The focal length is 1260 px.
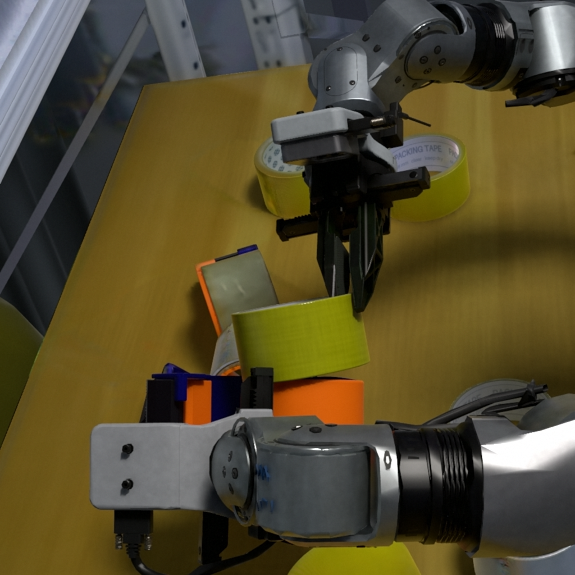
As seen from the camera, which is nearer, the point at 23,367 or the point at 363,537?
the point at 363,537

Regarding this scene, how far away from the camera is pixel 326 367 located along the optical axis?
79.3 cm

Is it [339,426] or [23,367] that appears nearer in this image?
[339,426]

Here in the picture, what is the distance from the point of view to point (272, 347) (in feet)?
2.61

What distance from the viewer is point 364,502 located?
0.61 meters

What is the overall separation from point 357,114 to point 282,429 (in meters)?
0.25

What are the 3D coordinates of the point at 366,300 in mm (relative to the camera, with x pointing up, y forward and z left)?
(-9, 814, -51)

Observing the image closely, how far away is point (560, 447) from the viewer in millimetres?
602

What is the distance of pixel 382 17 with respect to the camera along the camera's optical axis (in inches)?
34.64

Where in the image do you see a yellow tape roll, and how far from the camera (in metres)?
(299,347), 0.791 metres

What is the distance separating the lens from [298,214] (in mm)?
1264

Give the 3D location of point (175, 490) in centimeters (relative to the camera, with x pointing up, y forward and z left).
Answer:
(-11.5, 71.2, 6.3)

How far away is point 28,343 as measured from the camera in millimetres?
1432

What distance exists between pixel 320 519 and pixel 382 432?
5.3 cm

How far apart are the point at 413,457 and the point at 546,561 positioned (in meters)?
0.26

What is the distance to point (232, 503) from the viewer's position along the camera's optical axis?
0.67 metres

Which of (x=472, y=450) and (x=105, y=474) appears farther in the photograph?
(x=105, y=474)

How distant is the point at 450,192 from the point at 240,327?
451 millimetres
